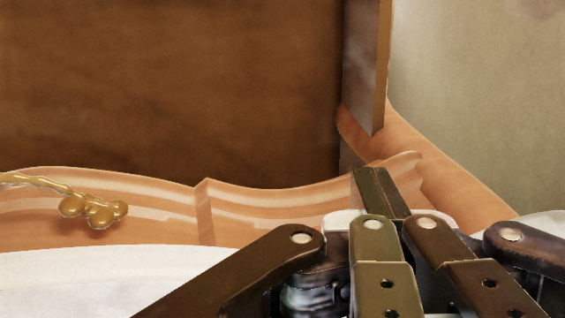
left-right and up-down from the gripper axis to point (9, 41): Left: 8.3 inches, then up: 0.8 inches
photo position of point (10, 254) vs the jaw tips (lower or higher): Lower
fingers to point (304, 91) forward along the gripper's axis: 9.3 inches
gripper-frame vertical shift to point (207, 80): Down: 0.5 inches
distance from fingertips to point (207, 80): 9.4 inches
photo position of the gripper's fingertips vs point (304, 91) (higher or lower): Lower
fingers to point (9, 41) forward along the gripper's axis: 7.9 inches
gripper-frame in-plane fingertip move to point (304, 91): Left: 0.3 inches, then down: 0.9 inches
